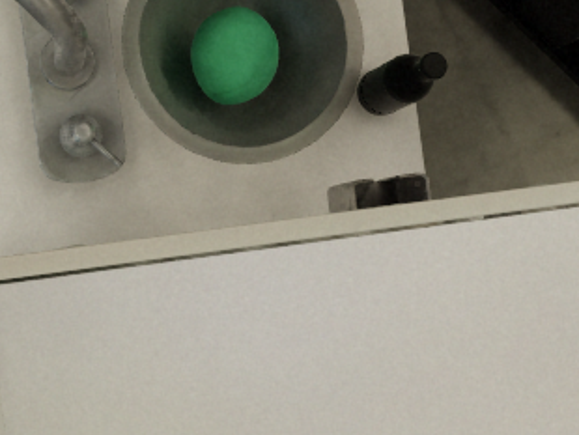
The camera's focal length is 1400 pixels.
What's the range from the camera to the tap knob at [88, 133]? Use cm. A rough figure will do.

86 centimeters.

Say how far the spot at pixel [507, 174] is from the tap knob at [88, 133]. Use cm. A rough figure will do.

112 centimeters.

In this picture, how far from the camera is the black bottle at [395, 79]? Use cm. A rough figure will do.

89 centimeters.

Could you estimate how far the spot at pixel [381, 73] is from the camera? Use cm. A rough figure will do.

90 centimeters.

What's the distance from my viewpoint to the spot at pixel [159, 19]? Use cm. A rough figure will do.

97 centimeters.

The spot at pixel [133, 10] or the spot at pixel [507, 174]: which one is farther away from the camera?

The spot at pixel [507, 174].

